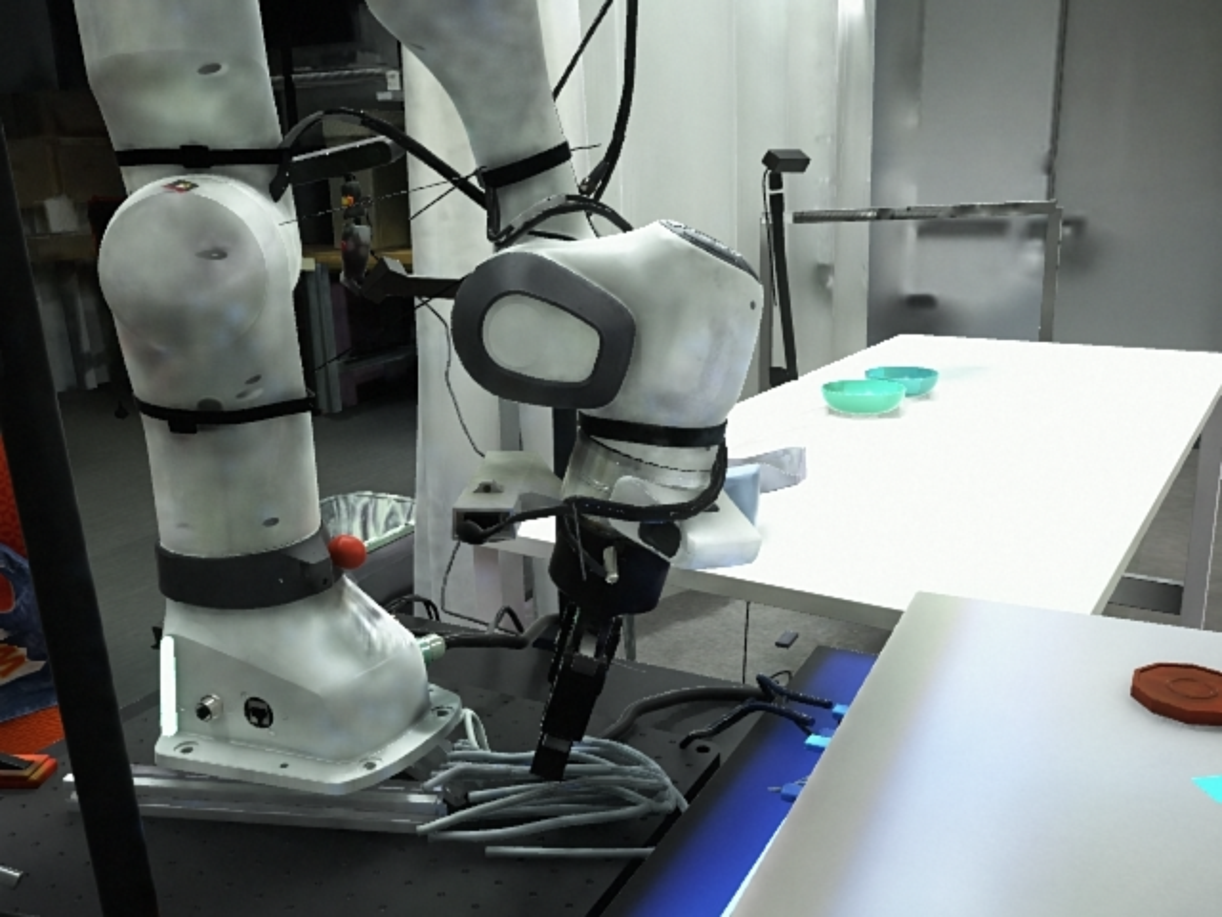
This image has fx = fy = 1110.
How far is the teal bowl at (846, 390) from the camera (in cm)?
193.2
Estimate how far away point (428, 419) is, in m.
1.89
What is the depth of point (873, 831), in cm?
52.0
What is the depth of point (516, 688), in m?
0.98
